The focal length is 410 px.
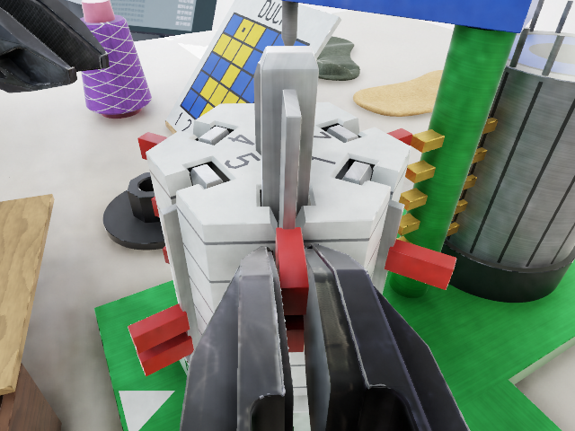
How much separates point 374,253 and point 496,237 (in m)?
0.10

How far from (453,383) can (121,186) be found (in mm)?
260

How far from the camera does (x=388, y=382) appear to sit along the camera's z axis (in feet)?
0.17

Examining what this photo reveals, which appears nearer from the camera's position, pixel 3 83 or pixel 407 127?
pixel 3 83

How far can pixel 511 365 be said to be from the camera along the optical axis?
0.19m

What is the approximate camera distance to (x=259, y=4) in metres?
0.34

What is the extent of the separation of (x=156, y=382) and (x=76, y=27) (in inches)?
5.66

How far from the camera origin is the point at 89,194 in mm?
305

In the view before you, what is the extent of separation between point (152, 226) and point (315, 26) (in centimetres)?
17.9

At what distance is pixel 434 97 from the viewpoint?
451 millimetres

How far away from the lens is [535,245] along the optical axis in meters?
0.20

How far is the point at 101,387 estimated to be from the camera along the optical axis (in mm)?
186

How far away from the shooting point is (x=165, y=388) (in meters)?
0.17

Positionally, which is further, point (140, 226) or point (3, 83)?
point (140, 226)

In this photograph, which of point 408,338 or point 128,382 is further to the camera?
point 128,382

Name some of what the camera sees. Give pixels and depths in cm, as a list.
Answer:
- orange-tan sock (420, 92): 46.2 cm

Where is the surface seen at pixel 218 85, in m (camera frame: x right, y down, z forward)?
(-0.059, -0.111, 0.349)

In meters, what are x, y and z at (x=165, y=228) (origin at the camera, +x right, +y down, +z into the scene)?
(-0.035, 0.004, 0.117)
